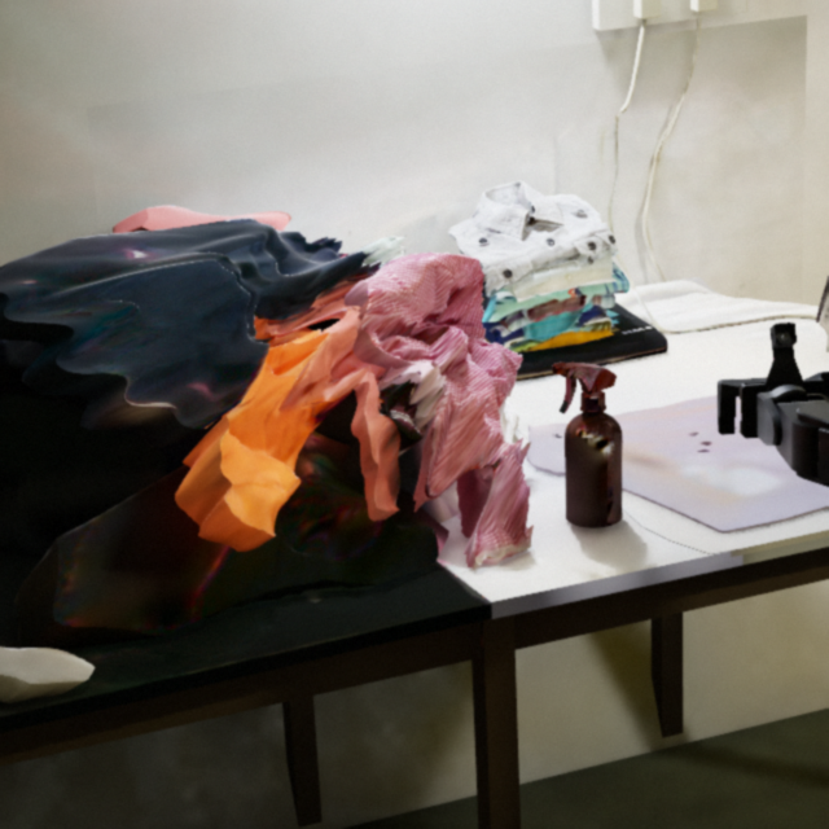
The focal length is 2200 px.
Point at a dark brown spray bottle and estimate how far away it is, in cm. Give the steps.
Position in the image: (588, 495)
Endpoints: (593, 413), (593, 528)
Size in the image = 528 - 413 = 115 px
Actual size ≈ 14.4 cm
Depth = focal length · actual size / size in the image = 2200 · 14.4 / 115 = 275.5 cm
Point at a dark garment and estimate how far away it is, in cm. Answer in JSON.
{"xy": [393, 397], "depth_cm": 271.5}
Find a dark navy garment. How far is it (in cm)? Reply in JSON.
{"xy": [148, 294], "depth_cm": 273.2}
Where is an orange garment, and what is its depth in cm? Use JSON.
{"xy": [242, 503], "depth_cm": 254.2}
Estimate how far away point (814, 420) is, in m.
2.46
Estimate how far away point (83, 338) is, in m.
2.68
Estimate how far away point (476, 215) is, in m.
3.30
